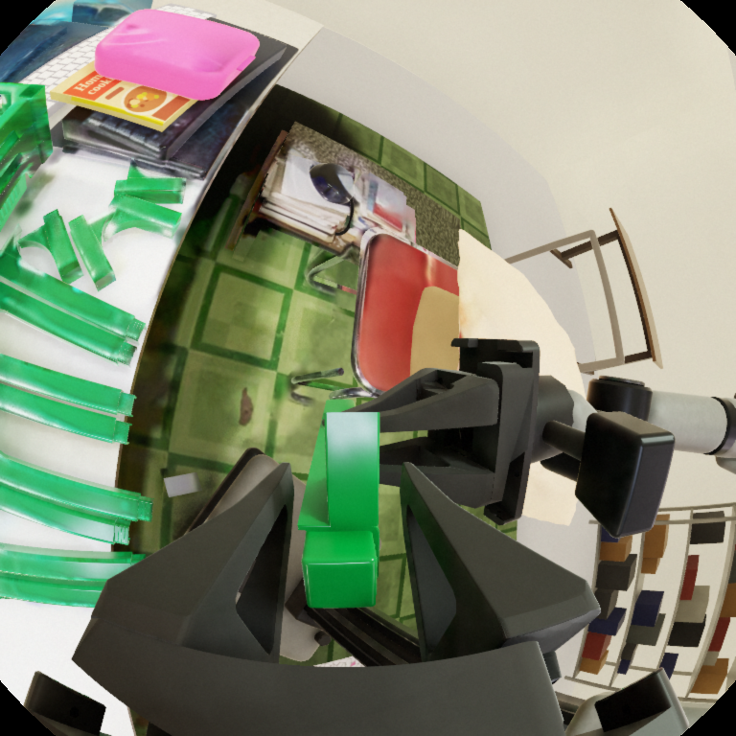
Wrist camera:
quick q: the red chair at pixel 390,285 farther from cam than the pink lunch box at pixel 211,53? -> yep
quick q: the green plastic strip at pixel 46,488 farther from cam than the green plastic block at pixel 345,539? -> yep
quick q: the point at 134,218 farther from cam than the point at 463,666? -> yep
quick q: the point at 259,536 farther from cam than the point at 267,461? -> nope
